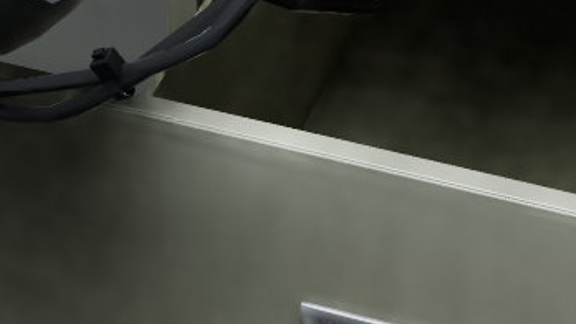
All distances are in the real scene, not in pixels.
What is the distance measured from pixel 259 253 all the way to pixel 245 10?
0.204m

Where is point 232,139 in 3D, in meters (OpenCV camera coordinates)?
(-0.018, -0.007, 0.800)

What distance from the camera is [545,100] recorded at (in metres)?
1.287

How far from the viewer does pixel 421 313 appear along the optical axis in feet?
2.690

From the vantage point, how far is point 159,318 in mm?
865

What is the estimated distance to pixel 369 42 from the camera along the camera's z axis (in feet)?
4.346

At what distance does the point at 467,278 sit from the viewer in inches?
31.62

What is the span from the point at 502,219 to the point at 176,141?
11.2 centimetres

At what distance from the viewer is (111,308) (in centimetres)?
87.0

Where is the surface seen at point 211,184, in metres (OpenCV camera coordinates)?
(-0.026, 0.007, 0.816)

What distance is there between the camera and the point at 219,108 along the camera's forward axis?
1113 millimetres

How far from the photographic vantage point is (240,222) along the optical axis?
32.36 inches

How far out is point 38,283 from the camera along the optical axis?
0.875 metres

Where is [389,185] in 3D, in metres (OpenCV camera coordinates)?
(0.033, 0.008, 0.789)
